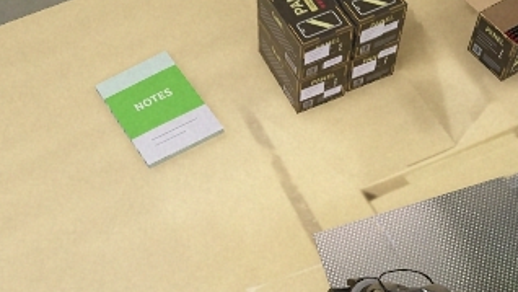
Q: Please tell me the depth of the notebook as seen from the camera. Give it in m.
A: 1.4
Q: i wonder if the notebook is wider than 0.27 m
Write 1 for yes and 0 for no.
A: 0
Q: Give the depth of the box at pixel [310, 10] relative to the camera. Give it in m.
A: 1.2
